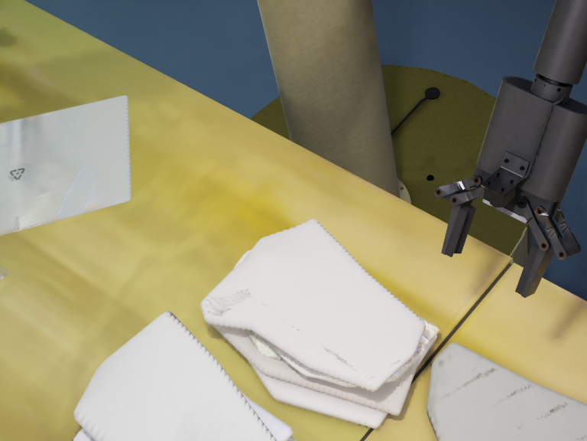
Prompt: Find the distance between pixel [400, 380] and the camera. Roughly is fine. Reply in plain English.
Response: The depth is 1.4 m.

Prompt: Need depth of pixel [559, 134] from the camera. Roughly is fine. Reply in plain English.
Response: Somewhere near 1.2 m.

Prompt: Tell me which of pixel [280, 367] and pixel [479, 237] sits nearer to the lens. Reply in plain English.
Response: Pixel [280, 367] is closest.

